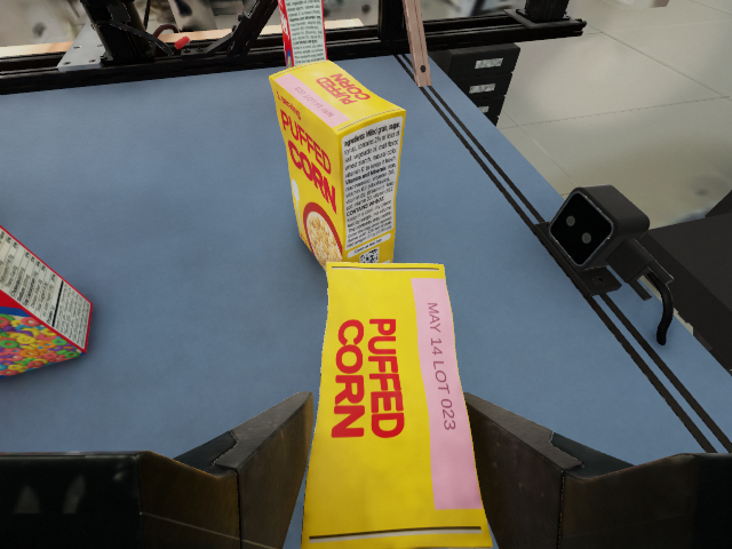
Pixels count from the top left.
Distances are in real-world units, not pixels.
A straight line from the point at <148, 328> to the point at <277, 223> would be 5.0 inches long.
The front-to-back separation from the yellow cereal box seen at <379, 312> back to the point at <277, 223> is 7.8 inches.
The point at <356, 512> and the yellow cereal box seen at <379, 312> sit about 1.9 inches from each other.
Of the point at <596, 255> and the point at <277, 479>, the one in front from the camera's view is the point at <277, 479>.
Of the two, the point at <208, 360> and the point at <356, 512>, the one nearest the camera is the point at <356, 512>.
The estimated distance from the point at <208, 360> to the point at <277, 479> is 6.6 inches.
